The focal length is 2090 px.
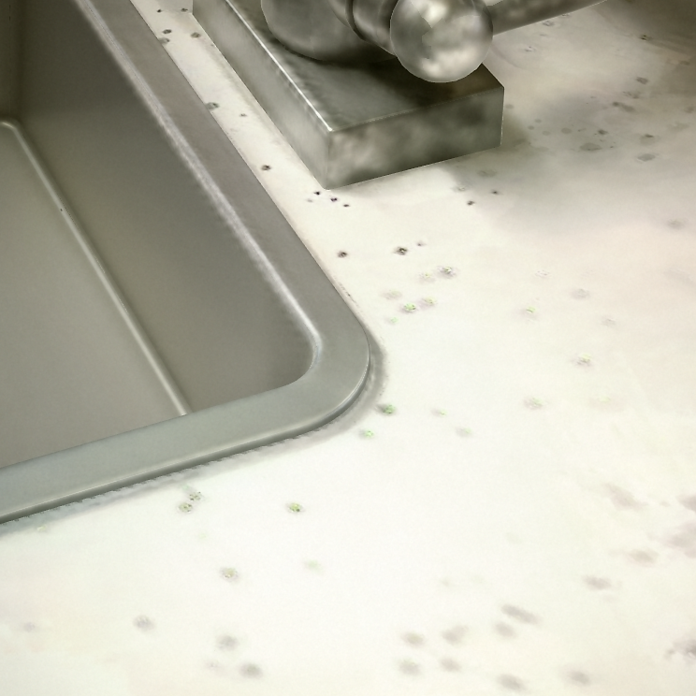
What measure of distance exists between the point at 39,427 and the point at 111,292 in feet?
0.19

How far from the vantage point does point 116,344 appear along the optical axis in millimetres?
577

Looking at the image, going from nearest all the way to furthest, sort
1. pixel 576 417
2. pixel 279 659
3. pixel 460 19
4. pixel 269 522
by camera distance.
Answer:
pixel 279 659
pixel 269 522
pixel 576 417
pixel 460 19

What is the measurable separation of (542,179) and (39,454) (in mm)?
148

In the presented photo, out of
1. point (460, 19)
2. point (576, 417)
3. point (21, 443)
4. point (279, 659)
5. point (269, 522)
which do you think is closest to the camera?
point (279, 659)

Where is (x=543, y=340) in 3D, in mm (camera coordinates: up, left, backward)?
(2, -45, -484)

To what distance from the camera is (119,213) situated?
582 millimetres

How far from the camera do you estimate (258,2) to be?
557mm

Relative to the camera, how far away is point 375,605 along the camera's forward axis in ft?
1.38

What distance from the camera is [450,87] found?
1.735ft

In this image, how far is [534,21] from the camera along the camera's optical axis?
510 millimetres

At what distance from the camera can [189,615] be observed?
41.6 centimetres

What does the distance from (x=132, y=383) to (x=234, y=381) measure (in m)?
0.05

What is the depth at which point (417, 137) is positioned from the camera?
0.53 m

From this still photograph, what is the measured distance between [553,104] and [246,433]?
154 mm

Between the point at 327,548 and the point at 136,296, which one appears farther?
the point at 136,296

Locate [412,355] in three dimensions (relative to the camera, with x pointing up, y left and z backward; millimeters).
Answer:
(-2, -15, -478)

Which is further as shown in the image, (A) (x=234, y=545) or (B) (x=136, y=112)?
(B) (x=136, y=112)

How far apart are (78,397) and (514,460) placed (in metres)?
0.15

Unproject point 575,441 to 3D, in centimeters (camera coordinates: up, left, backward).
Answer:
(-2.0, -5.0, -45.8)

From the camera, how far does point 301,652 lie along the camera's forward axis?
410 mm

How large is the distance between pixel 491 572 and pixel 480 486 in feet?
0.08

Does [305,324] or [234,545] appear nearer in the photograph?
[234,545]
